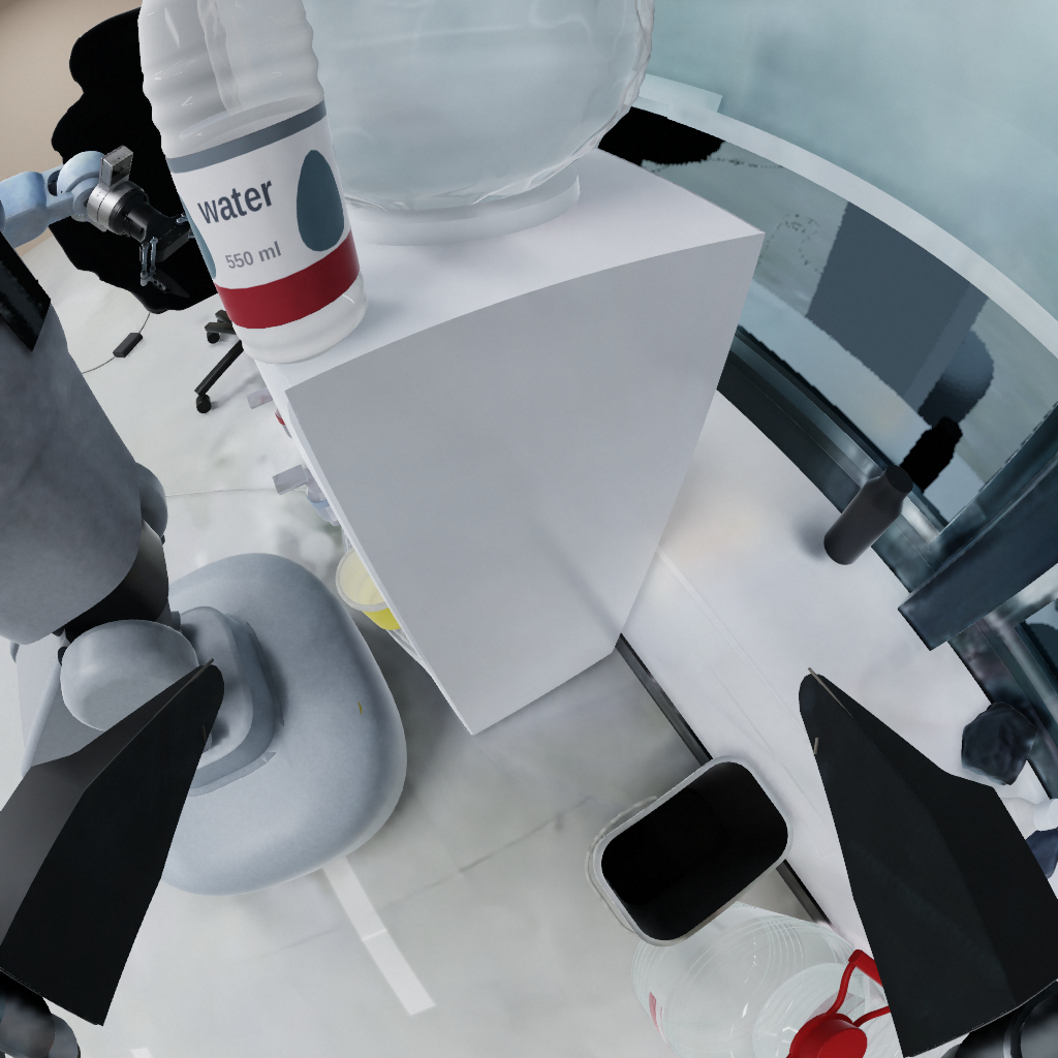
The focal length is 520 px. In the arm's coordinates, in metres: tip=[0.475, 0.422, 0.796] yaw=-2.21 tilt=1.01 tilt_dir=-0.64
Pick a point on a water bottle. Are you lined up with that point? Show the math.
Water bottle: at (292, 254)
Spot straight below the gripper: (529, 805)
Gap right in the image ≈ -0.082 m
Gap up in the image ≈ 0.144 m
Image right, in the arm's axes = (cos(yaw), sin(yaw)) = (cos(-2.21), sin(-2.21)) = (-0.597, -0.803)
Image up, in the arm's axes = (-sin(yaw), cos(yaw)) = (0.803, -0.597)
Move = gap right · image right + gap up · image up = -0.082 · (-0.597, -0.803) + 0.144 · (0.803, -0.597) = (0.165, -0.020) m
New position = tip + move = (0.475, 0.422) + (0.165, -0.020) = (0.640, 0.402) m
Length of the move = √(0.165² + (-0.020)²) = 0.166 m
Lined up (within 0.02 m)? 0.166 ≥ 0.02, so no
